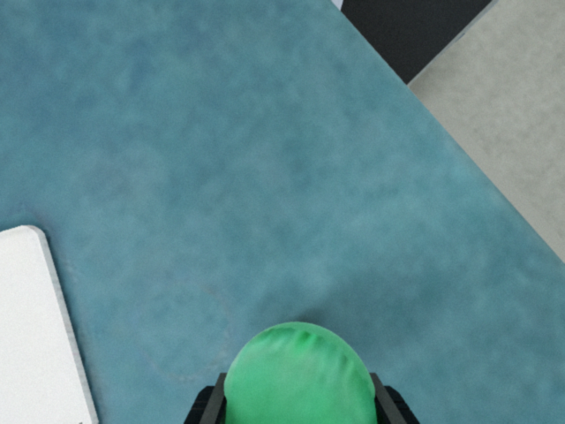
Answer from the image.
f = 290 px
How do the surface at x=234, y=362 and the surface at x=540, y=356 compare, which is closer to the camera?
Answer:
the surface at x=234, y=362
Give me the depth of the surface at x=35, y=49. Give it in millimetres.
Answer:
about 203 mm
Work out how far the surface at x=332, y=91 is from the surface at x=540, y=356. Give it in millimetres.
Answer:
about 240 mm
